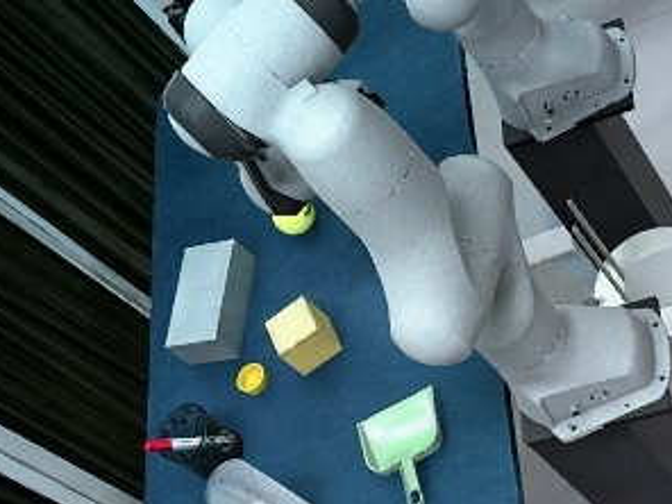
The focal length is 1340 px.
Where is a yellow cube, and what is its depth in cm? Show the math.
Pixel: (312, 334)
Endpoints: (284, 309), (321, 362)
Apparent size = √((321 - 284)² + (362 - 309)²) = 65 px
Actual size ≈ 9.7 cm
Distance from the camera = focal length × actual size / apparent size = 1340 × 9.7 / 65 = 200.0 cm
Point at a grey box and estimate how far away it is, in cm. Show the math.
Pixel: (198, 300)
Endpoints: (200, 362), (221, 240)
Apparent size = √((221 - 200)² + (362 - 240)²) = 124 px
Actual size ≈ 19.6 cm
Distance from the camera = focal length × actual size / apparent size = 1340 × 19.6 / 124 = 211.8 cm
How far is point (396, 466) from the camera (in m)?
1.848
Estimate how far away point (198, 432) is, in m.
2.028
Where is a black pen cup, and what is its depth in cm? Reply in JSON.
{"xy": [228, 452], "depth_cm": 201.3}
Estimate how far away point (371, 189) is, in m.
1.341
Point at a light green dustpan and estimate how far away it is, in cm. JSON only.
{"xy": [407, 425], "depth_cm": 189.4}
